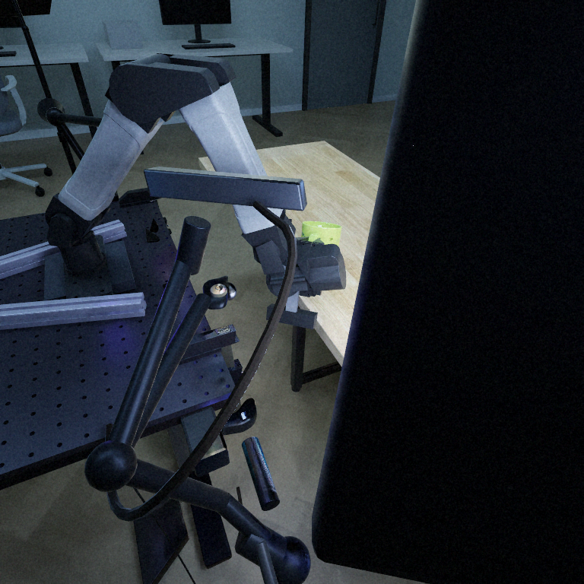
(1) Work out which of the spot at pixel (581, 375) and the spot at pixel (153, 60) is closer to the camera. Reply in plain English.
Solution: The spot at pixel (581, 375) is closest.
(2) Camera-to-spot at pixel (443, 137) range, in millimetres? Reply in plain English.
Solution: Maybe 130 mm.
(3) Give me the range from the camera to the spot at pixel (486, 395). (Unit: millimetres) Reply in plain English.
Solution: Approximately 140 mm.
